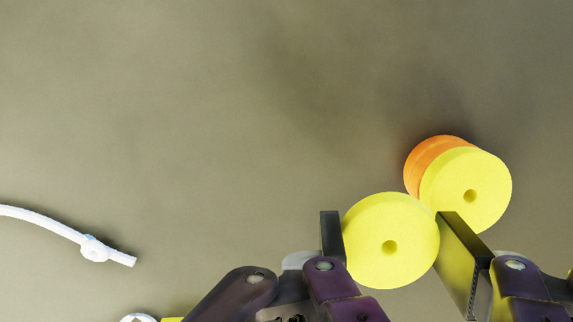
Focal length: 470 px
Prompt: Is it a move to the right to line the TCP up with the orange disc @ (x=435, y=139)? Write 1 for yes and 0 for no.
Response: 1

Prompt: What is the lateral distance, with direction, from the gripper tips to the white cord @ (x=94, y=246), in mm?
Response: left 126 mm

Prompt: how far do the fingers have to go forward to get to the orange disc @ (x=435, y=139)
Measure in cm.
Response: 4.2 cm

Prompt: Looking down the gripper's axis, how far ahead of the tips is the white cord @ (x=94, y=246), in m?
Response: 0.036 m

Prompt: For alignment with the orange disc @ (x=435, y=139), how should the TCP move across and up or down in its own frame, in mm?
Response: right 27 mm; up 24 mm

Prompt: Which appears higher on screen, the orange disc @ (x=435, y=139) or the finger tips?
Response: the orange disc @ (x=435, y=139)

